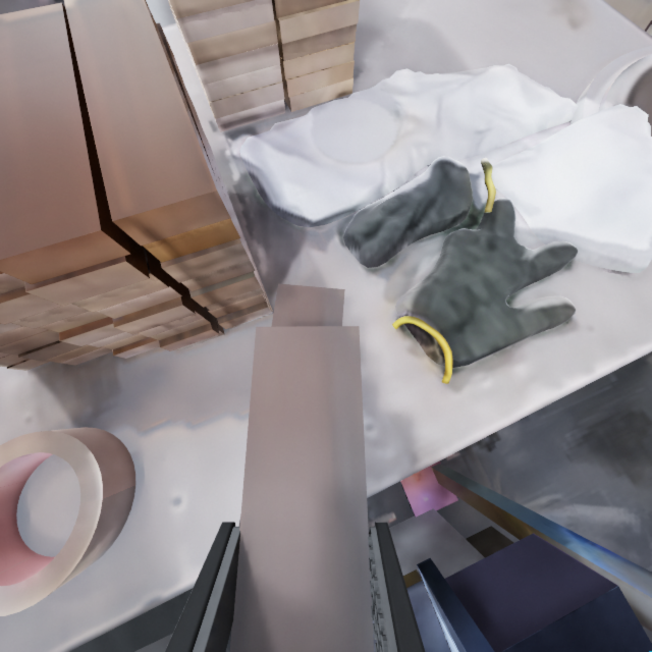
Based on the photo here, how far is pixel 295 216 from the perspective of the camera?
0.286 meters

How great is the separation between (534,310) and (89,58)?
370 millimetres

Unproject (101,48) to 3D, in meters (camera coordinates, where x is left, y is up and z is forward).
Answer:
(0.124, 0.154, 0.141)

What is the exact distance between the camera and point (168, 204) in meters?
0.110

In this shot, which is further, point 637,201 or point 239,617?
point 637,201

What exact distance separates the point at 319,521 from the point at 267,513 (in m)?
0.019

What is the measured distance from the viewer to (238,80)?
11.45 inches

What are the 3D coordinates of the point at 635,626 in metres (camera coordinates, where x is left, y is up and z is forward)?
(-0.183, -0.178, 0.151)

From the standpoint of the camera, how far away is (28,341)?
18.6 centimetres

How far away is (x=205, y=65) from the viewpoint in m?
0.267

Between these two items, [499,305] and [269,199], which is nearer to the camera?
[499,305]

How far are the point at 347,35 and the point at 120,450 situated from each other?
1.612 ft

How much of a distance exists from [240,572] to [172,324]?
16.5cm

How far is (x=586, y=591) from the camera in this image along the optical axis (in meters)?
0.160

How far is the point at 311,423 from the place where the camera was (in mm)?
99

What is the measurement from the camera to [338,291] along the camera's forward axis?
0.556 ft

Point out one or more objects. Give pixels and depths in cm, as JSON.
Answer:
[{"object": "crumpled white sheet", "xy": [487, 113], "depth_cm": 33.4}, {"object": "brown board", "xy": [187, 337], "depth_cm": 21.7}, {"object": "pale board", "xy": [328, 18], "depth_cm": 27.2}, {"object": "open grey glove", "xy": [477, 329], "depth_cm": 24.1}]

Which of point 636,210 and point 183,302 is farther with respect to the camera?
point 636,210
